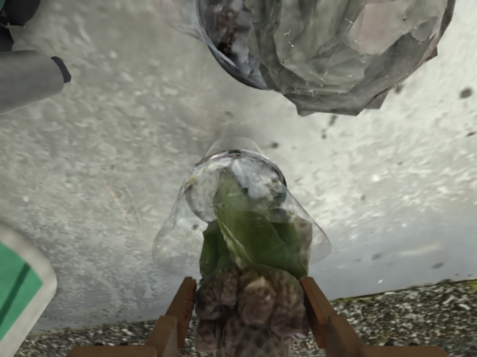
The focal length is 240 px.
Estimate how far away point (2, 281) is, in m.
0.336
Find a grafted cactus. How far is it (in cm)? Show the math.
Location: (241, 202)
Edges: (183, 181), (295, 341)
Size in the image = sqrt((295 - 183)^2 + (341 - 181)^2) = 195 px
Real size ≈ 11.7 cm
Depth = focal length * real size / size in the image = 240 * 11.7 / 195 = 14.4 cm
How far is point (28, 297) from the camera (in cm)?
37.1
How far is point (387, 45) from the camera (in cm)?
7.6
